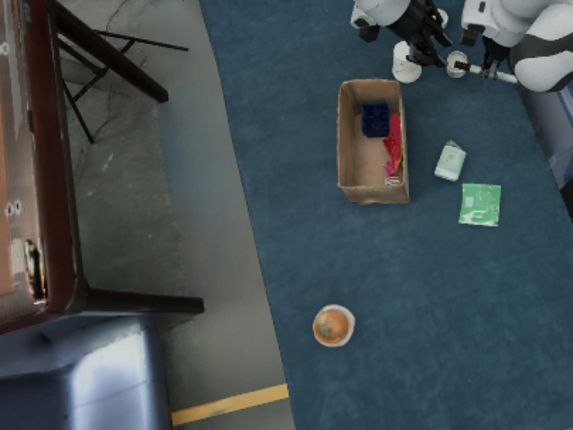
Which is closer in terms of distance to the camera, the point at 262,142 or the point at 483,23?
the point at 483,23

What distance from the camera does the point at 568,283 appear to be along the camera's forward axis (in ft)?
2.935

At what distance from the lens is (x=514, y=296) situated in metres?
0.927

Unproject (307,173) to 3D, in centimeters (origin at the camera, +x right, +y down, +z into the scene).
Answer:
(6.2, -10.2, 113.9)

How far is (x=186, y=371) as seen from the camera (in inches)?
75.63

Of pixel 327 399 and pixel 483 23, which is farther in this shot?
pixel 327 399

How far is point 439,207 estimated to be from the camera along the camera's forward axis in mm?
1021

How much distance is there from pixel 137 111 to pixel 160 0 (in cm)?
55.8

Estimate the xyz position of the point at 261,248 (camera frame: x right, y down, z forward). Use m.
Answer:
(-0.043, 0.075, 1.132)

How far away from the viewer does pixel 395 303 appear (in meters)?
1.007

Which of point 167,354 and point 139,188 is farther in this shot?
point 139,188

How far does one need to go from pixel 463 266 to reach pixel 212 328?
118.8 cm

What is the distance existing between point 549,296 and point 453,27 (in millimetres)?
710

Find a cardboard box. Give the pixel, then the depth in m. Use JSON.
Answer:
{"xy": [364, 167], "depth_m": 1.092}

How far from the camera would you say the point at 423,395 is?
0.947 m

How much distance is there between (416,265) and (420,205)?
13.9 cm

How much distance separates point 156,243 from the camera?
2080 millimetres

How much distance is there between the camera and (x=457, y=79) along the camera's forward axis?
1074 mm
